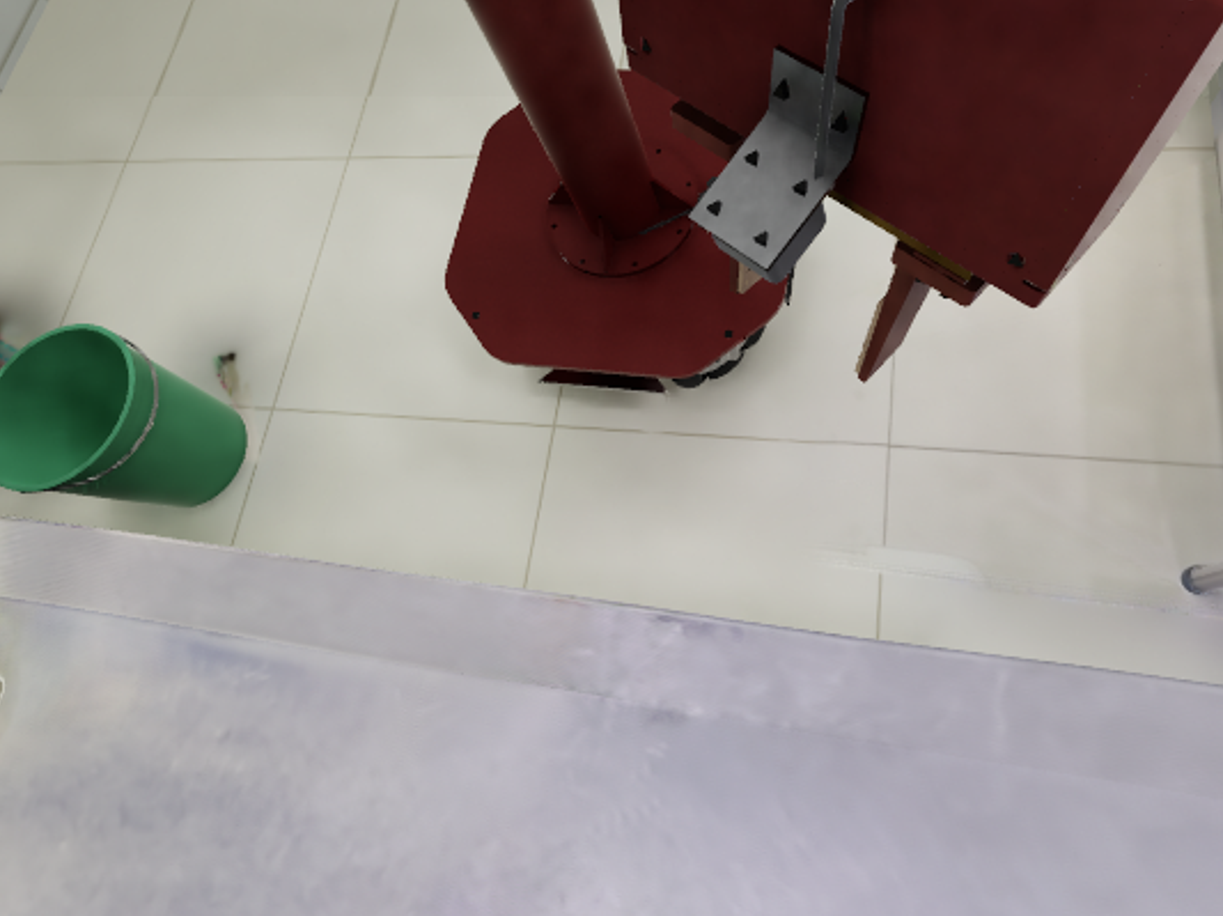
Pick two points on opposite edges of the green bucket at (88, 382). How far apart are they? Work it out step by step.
Actual size ≈ 27.7 cm
Edge pixels: (105, 497), (121, 335)
Size in the image = sqrt((121 - 105)^2 + (497 - 335)^2) = 163 px
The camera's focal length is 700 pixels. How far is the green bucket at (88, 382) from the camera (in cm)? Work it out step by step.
Distance = focal length * actual size / size in the image = 700 * 27.7 / 163 = 119.0 cm
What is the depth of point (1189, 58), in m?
0.115
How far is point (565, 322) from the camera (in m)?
1.085
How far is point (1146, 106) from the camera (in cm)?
12.4
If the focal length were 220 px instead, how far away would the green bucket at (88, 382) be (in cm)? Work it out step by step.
Distance = focal length * actual size / size in the image = 220 * 27.7 / 163 = 37.4 cm
